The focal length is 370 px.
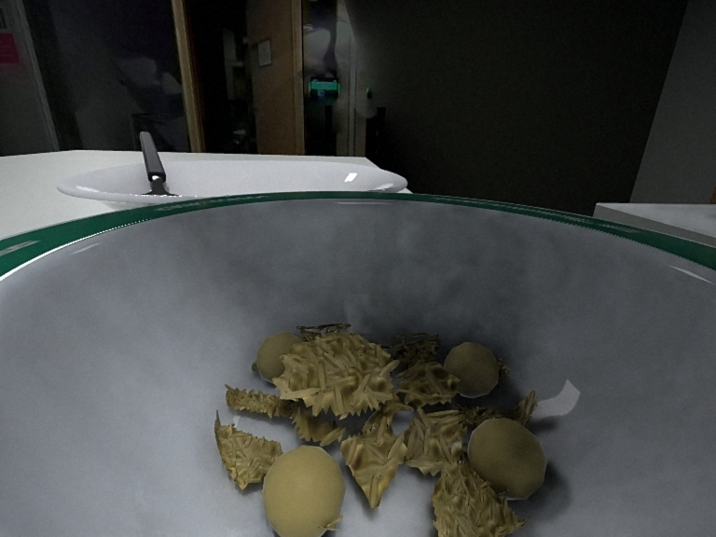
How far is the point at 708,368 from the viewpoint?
2.50 inches

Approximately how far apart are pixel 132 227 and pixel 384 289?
0.258 ft

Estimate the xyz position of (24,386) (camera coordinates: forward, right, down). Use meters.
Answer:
(0.050, -0.045, 0.016)

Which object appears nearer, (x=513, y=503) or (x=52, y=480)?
(x=52, y=480)

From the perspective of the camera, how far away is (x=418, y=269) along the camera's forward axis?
13.1cm

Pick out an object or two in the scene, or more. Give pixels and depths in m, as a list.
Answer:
- rice (404, 354): 0.110 m

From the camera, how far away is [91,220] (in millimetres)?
94

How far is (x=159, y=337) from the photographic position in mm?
87

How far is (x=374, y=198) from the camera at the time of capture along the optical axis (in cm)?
13.7

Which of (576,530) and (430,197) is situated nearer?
(576,530)

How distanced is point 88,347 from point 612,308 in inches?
4.51

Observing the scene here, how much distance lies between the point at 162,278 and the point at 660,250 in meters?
0.121

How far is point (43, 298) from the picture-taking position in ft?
0.206

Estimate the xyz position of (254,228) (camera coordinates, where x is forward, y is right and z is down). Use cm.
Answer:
(12.0, -3.4, -1.3)

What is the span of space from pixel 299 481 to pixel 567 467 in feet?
0.171

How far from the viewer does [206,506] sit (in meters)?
0.062

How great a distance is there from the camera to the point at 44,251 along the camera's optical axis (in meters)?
0.070

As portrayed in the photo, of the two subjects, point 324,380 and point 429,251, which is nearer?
point 324,380
